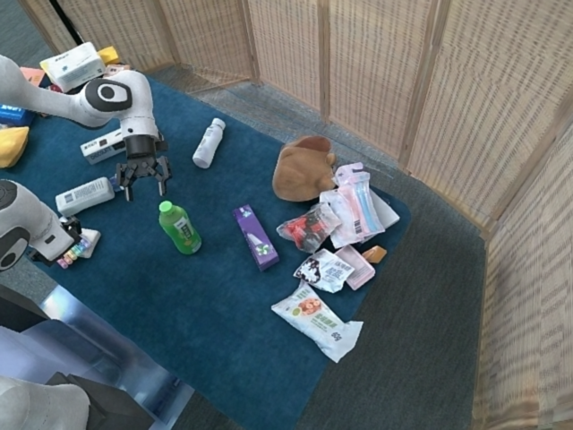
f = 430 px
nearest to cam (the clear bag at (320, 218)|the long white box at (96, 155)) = The clear bag
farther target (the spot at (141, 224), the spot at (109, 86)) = The spot at (141, 224)
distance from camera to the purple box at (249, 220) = 1.182 meters
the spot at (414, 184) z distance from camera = 2.107 meters
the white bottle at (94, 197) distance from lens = 1.259 meters
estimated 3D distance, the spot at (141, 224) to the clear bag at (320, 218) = 0.526 meters
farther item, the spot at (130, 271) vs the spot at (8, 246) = The spot at (130, 271)
